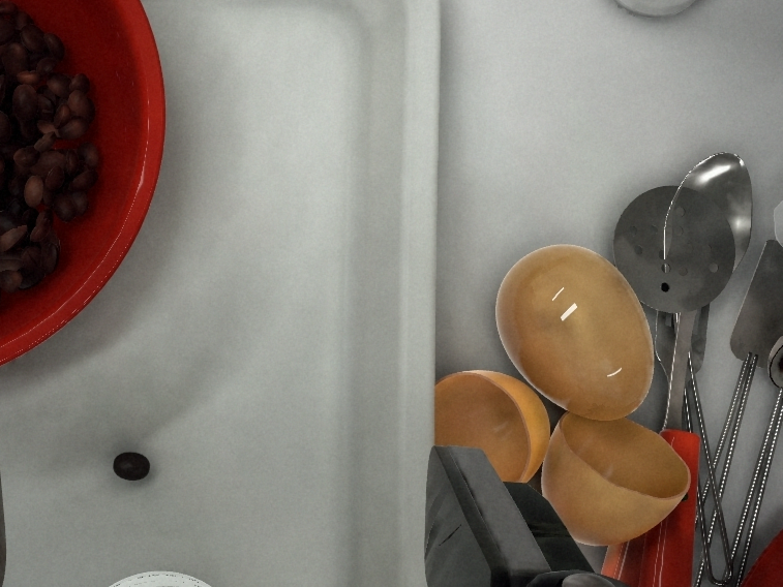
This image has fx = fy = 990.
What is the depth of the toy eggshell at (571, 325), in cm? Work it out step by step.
Real span ≈ 6.3 cm
Opposite edges: (525, 255), (630, 413)
Span in pixels = √((630 − 525)² + (413 − 255)²) = 190 px
Distance = focal length × real span ÷ span in pixels = 990 × 6.3 ÷ 190 = 32.8 cm
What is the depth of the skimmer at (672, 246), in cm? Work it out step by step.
Real span ≈ 4.7 cm
Opposite edges: (633, 200), (716, 297)
Span in pixels = √((716 − 633)² + (297 − 200)²) = 128 px
Distance = focal length × real span ÷ span in pixels = 990 × 4.7 ÷ 128 = 36.4 cm
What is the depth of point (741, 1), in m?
0.383
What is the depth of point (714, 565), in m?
0.362
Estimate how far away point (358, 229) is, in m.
0.353
